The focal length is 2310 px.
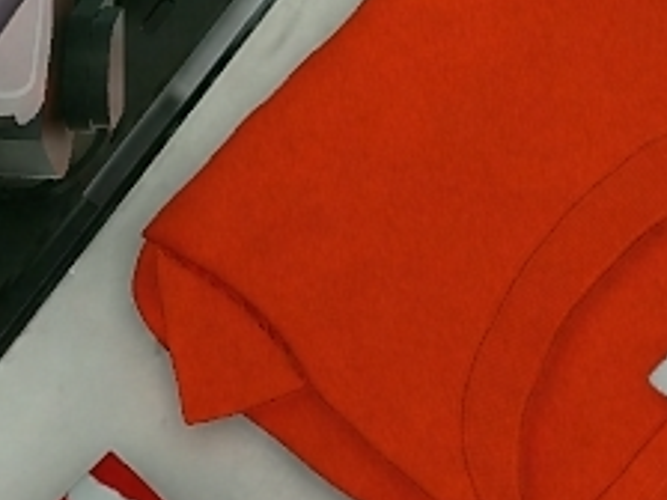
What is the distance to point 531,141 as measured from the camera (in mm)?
796

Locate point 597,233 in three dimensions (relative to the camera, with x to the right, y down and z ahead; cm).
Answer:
(9.0, -0.6, 78.8)

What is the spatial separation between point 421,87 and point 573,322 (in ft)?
0.318

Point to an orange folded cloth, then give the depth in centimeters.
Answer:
(525, 96), 80.0 centimeters

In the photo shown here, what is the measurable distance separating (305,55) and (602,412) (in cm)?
16.5

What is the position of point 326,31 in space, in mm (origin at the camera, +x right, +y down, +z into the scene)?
(-3, -77, 821)

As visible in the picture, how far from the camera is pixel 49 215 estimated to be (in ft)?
2.594

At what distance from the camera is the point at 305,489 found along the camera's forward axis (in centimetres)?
78.4

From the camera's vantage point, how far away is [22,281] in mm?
798

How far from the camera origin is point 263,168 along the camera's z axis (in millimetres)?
793

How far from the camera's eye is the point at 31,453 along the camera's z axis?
0.787m

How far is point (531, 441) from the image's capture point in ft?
2.549

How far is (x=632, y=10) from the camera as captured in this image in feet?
2.646
